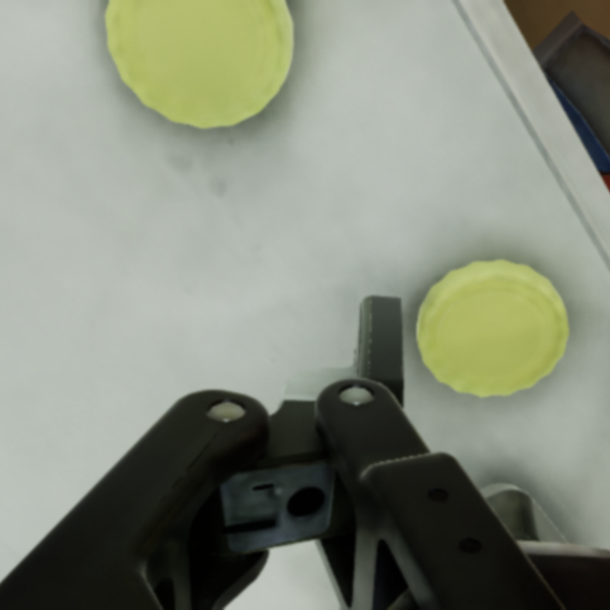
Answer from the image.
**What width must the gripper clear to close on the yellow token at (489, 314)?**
Around 3.2 centimeters.

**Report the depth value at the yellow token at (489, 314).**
Around 17.7 centimeters.

